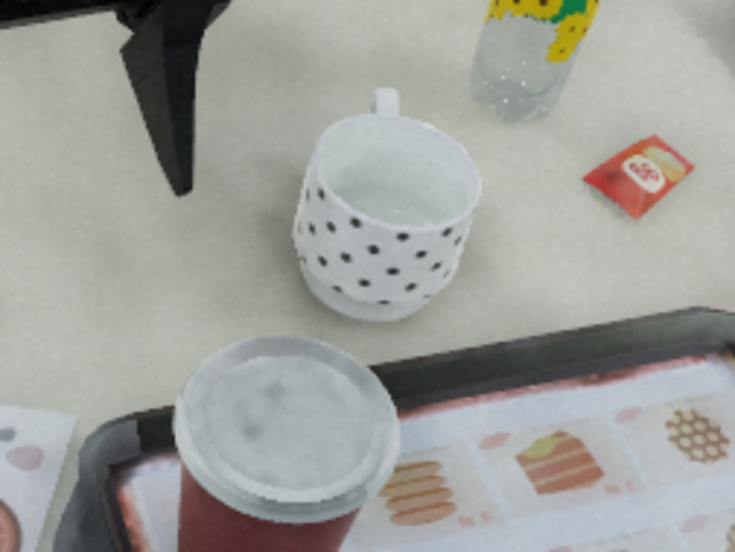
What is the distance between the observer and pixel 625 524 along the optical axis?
0.730 metres

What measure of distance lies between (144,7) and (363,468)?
199mm

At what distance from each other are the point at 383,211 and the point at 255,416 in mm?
274

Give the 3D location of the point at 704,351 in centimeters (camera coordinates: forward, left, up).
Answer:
(83.1, -19.4, -4.4)

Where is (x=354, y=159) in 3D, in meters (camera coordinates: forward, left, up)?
(0.810, 0.007, 0.065)

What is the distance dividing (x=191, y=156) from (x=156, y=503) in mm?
195

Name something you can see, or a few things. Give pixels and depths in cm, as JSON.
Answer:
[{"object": "white polka dot mug", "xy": [398, 243], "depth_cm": 73.9}]

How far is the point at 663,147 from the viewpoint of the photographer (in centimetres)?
95.4

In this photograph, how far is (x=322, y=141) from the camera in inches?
30.19

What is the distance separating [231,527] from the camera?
57.0 centimetres

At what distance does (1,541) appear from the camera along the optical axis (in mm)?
659

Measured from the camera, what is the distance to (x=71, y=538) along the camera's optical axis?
25.41 inches

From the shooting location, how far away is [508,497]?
726mm

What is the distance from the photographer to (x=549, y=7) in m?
0.868
